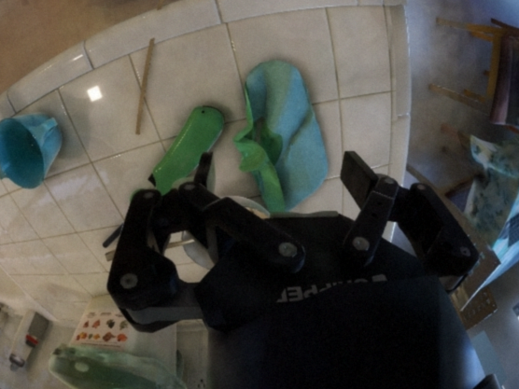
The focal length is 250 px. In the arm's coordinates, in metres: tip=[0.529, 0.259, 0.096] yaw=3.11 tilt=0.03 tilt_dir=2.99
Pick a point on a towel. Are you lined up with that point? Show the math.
Towel: at (289, 152)
Where the gripper would land: (258, 108)
Error right in the image ≈ 0.037 m
Error up in the image ≈ -0.051 m
Image right, in the arm's axes = (cos(yaw), sin(yaw)) = (cos(3.11), sin(3.11)) = (-1.000, 0.032)
Image up, in the arm's axes = (-sin(yaw), cos(yaw)) = (-0.032, -1.000)
Move = error right · image right + error up · image up = 0.037 · (-1.000, 0.032) + (-0.051) · (-0.032, -1.000) = (-0.035, 0.052) m
New position = tip + move = (0.529, 0.259) + (-0.035, 0.052) = (0.494, 0.311) m
Distance to move = √((-0.035)² + 0.052²) = 0.063 m
Lined up (within 0.02 m)? 0.063 ≥ 0.02, so no
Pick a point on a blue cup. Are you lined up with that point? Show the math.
Blue cup: at (39, 144)
Where the gripper would land: (258, 108)
Error right in the image ≈ -0.250 m
Error up in the image ≈ -0.001 m
Image right, in the arm's axes = (cos(yaw), sin(yaw)) = (cos(3.11), sin(3.11)) = (-1.000, 0.032)
Image up, in the arm's axes = (-sin(yaw), cos(yaw)) = (-0.032, -1.000)
Move = error right · image right + error up · image up = -0.250 · (-1.000, 0.032) + (-0.001) · (-0.032, -1.000) = (0.250, -0.007) m
New position = tip + move = (0.529, 0.259) + (0.250, -0.007) = (0.779, 0.252) m
Distance to move = √(0.250² + (-0.007)²) = 0.250 m
Lined up (within 0.02 m)? 0.250 ≥ 0.02, so no
